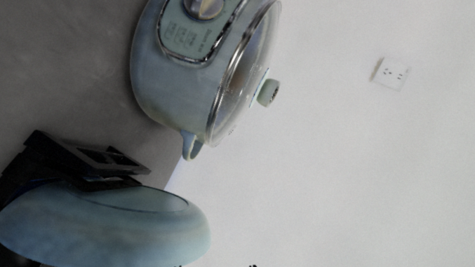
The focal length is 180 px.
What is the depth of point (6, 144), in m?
0.155
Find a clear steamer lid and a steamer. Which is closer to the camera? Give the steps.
Clear steamer lid: pixel (257, 55), depth ≈ 20.1 cm
Steamer: pixel (165, 51), depth ≈ 17.6 cm
Comparison: 17.6 < 20.1
Answer: steamer
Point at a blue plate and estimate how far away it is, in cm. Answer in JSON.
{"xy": [57, 223], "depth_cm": 11.7}
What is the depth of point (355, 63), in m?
0.584
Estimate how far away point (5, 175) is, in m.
0.162
